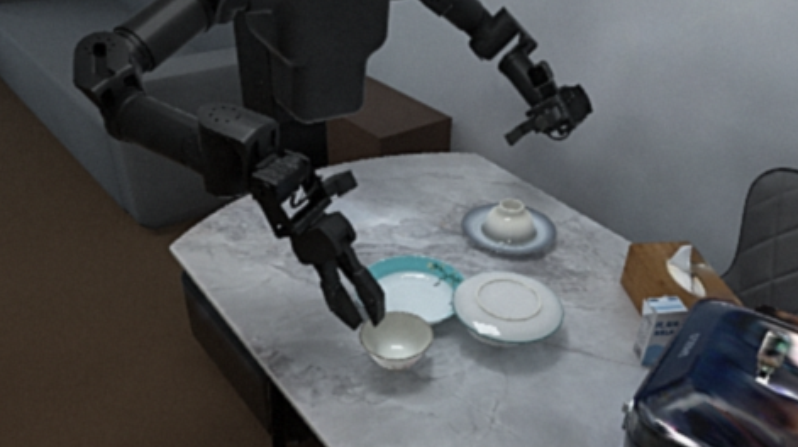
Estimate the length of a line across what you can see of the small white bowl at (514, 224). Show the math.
Real span ≈ 10.4 cm
Edges: (482, 222), (533, 222)
Apparent span = 533 - 482 = 51 px
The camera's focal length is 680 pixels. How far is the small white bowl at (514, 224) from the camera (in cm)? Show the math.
Depth = focal length × real span / apparent span = 680 × 10.4 / 51 = 138.7 cm
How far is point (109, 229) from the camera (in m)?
2.717
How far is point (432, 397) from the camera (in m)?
1.035
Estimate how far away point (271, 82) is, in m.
1.516
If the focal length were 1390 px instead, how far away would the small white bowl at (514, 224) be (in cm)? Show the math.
Depth = focal length × real span / apparent span = 1390 × 10.4 / 51 = 283.5 cm
